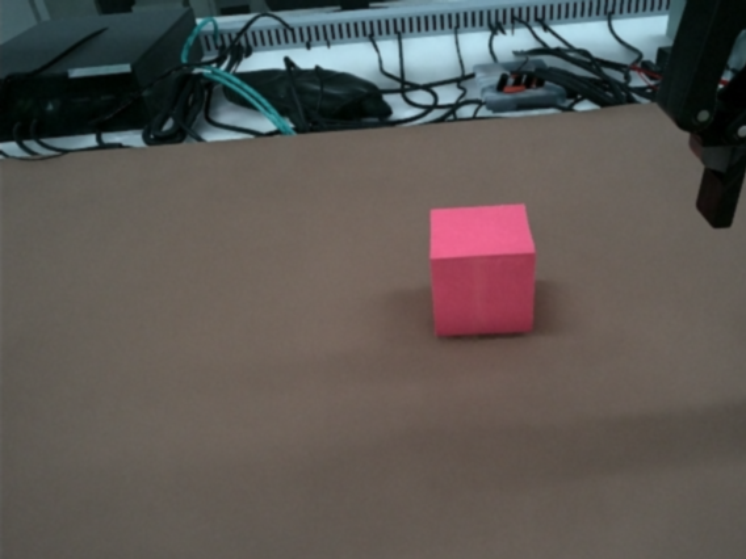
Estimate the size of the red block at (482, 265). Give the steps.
True size ≈ 8.2 cm
Opposite edges: (479, 206), (487, 333)
Size in pixels = √((487 − 479)² + (333 − 206)²) = 127 px
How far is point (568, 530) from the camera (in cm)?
29.2
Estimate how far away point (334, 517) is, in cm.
30.6
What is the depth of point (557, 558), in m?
0.28
